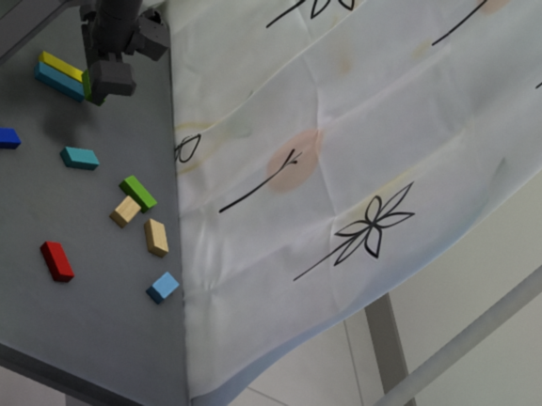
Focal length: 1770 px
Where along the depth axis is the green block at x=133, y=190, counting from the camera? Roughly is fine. 2.5 m
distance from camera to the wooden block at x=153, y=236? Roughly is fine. 2.5 m
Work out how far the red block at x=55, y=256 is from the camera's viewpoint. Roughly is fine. 2.3 m
